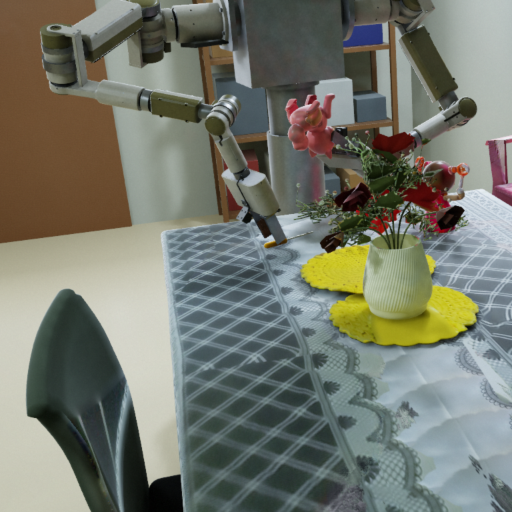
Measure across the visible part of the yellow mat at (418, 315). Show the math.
Physical size ≈ 26.3 cm
Opposite edges: (334, 325), (478, 309)
Size in the image = sqrt((478 - 334)^2 + (325 - 309)^2) = 145 px
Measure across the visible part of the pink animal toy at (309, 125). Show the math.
Physical size ≈ 14.0 cm
Opposite edges: (309, 153), (310, 94)
Size in the image = sqrt((310 - 309)^2 + (153 - 94)^2) = 59 px
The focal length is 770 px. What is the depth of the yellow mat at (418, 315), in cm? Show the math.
Depth = focal length * physical size / size in the image = 770 * 26.3 / 145 = 139.7 cm
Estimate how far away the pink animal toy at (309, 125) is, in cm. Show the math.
Depth = focal length * physical size / size in the image = 770 * 14.0 / 59 = 182.7 cm
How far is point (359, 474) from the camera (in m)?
0.984
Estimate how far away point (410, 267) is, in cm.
135.3
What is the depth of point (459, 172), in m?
1.762
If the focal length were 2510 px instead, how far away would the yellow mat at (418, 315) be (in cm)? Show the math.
Depth = focal length * physical size / size in the image = 2510 * 26.3 / 145 = 455.3 cm
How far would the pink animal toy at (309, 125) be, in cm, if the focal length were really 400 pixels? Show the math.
Depth = focal length * physical size / size in the image = 400 * 14.0 / 59 = 94.9 cm
